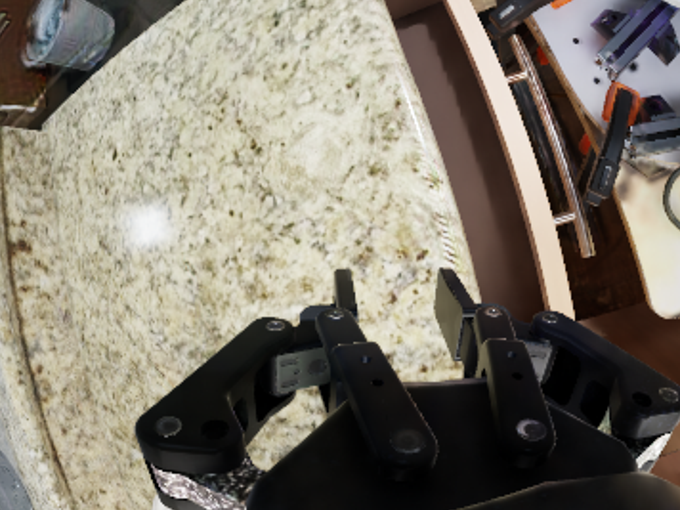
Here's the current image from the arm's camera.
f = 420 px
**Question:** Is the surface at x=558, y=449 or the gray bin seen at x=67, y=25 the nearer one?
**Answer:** The surface at x=558, y=449

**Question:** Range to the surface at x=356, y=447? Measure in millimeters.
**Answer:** 77 millimeters

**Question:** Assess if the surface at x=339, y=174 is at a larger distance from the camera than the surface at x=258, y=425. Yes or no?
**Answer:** Yes

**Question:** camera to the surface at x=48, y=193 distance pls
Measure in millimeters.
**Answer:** 460 millimeters

